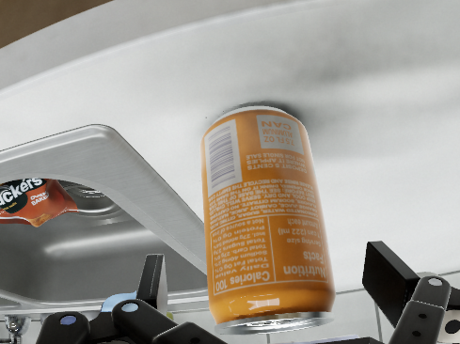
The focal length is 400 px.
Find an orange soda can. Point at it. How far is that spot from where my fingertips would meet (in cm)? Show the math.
Where the fingertips would meet: pixel (263, 256), depth ~ 17.3 cm
Orange soda can: pixel (252, 147), depth ~ 17.5 cm
Forward = object depth - fingertip depth = 17.5 - 17.3 = 0.2 cm
Right of the fingertips ~ -0.5 cm
Down from the fingertips ~ -4.9 cm
Straight-line distance = sqrt(forward**2 + right**2 + down**2) = sqrt(0.2**2 + (-0.5)**2 + (-4.9)**2) = 4.9 cm
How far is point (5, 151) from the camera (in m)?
0.211
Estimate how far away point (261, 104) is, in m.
0.190
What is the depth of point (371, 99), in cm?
18.5
